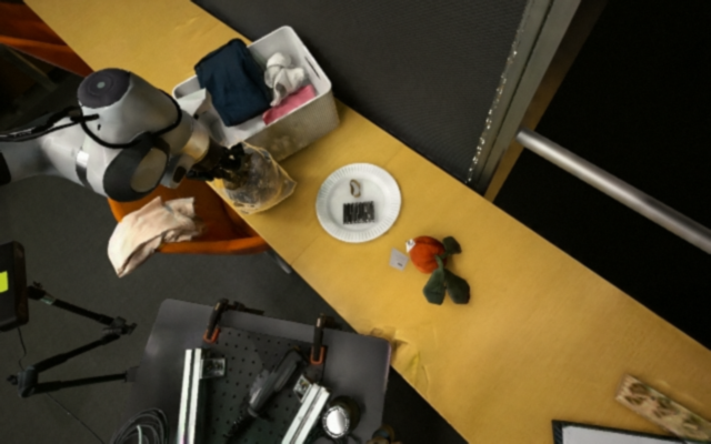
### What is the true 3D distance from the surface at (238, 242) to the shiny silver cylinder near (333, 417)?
About 59.1 cm

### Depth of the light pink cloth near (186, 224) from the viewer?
About 95.1 cm

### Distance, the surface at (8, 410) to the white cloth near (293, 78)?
About 215.6 cm

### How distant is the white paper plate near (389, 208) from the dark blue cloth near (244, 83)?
About 53.2 cm

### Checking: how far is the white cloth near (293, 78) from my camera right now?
About 96.7 cm

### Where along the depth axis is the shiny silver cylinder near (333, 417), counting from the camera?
About 62.5 cm

